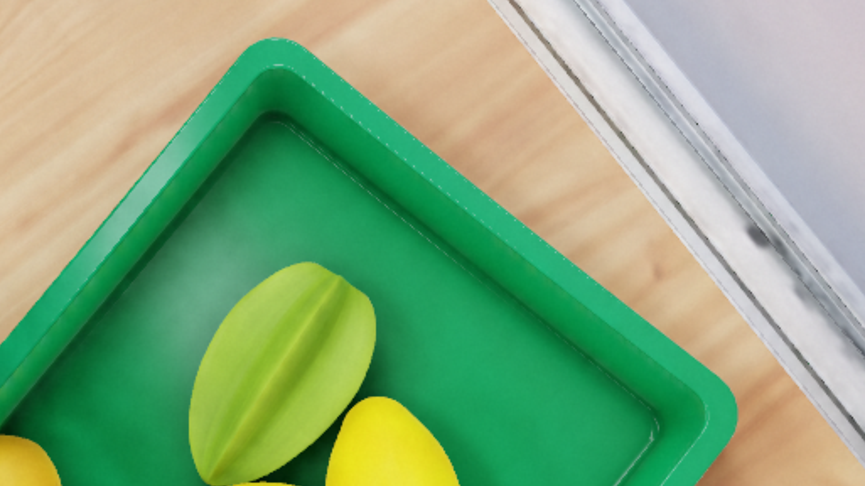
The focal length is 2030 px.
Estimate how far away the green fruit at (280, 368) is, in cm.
81.5
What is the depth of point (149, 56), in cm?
87.7
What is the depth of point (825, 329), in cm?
91.1
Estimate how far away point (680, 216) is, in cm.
92.6
